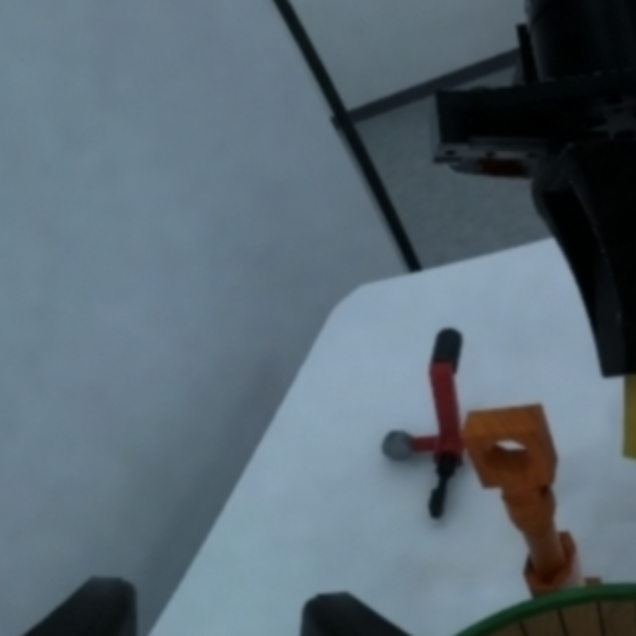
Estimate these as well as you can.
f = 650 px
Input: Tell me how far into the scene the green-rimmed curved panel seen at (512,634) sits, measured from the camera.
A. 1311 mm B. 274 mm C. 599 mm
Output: B
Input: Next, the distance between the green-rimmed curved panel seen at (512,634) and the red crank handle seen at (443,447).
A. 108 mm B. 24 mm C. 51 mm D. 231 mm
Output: D
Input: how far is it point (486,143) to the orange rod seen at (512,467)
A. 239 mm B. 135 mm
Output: B
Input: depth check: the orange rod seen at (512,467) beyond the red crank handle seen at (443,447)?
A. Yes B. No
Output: B
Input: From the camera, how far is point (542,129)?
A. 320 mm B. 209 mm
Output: B
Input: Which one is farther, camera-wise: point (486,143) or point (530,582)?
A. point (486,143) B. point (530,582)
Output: B
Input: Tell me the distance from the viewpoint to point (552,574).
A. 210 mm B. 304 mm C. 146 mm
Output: B
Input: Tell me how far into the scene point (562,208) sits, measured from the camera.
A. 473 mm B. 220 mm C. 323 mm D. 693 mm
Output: B
